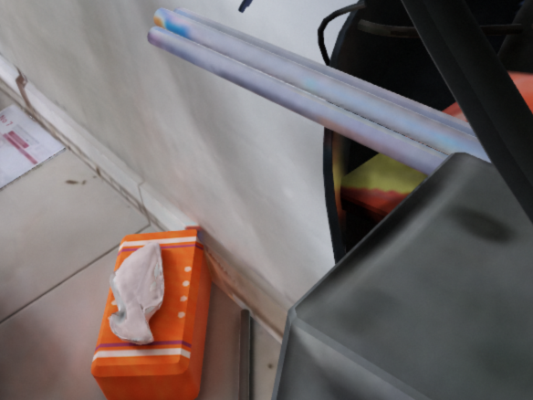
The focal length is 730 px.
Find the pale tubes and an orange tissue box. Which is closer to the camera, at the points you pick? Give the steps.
Pale tubes: pixel (276, 61), depth ≈ 25.7 cm
Orange tissue box: pixel (143, 345), depth ≈ 84.7 cm
Comparison: 25.7 < 84.7
Closer: pale tubes
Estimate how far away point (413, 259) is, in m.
0.142
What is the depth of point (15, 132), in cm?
135.4
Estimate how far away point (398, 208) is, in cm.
15.4
